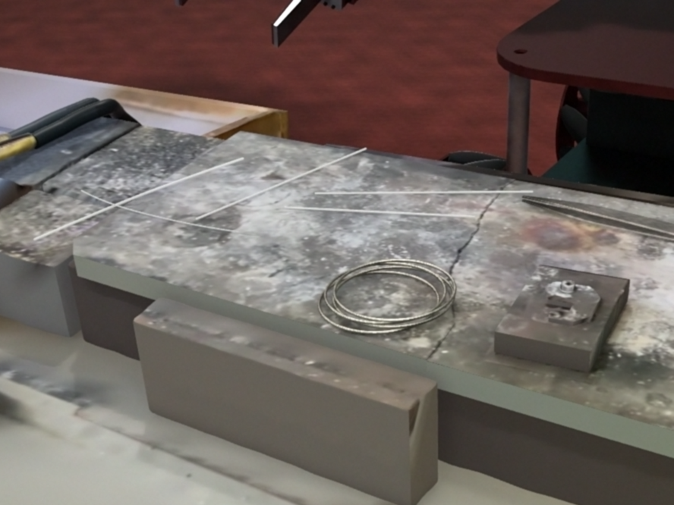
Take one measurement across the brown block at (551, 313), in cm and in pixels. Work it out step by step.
Real size ≈ 4.8 cm
Opposite edges: (512, 305), (613, 326)
Size in pixels = sqrt((613 - 512)^2 + (326 - 305)^2) = 103 px
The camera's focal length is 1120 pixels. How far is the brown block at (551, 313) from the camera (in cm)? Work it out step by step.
Distance from the camera = focal length * real size / size in pixels = 1120 * 4.8 / 103 = 52.2 cm
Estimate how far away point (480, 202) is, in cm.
66.1
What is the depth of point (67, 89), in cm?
126.3
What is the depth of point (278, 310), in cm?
57.6
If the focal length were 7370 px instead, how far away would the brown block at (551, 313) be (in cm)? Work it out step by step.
Distance from the camera = focal length * real size / size in pixels = 7370 * 4.8 / 103 = 343.5 cm
